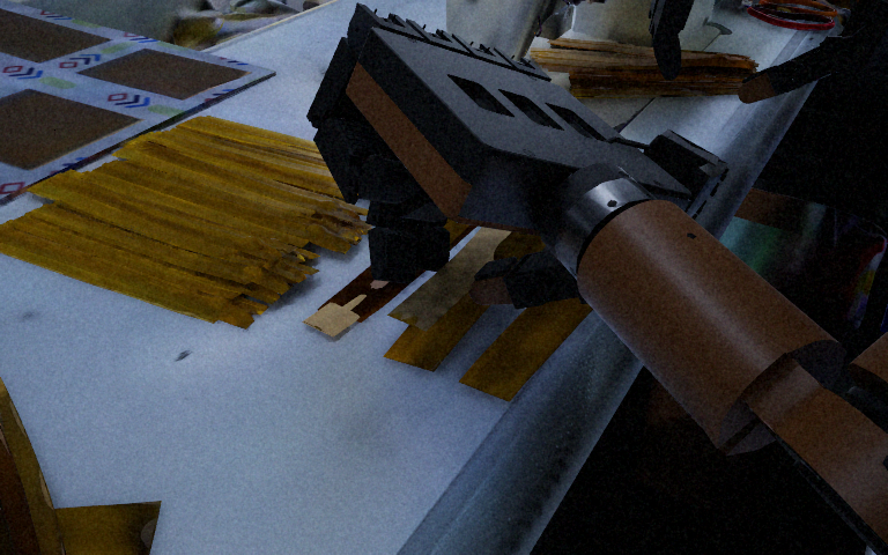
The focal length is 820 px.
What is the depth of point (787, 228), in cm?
129.4
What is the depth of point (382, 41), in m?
0.370
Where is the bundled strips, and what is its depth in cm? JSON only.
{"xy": [583, 63], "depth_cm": 88.8}
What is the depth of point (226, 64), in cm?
85.7
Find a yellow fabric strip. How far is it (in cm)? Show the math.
Position in the image: (530, 350)
Edge pixels: (507, 328), (544, 361)
Apparent span = sqrt((544 - 507)**2 + (361 - 328)**2) = 50 px
Real span ~ 3.2 cm
Distance = focal length * real span / apparent span = 820 * 3.2 / 50 = 52.5 cm
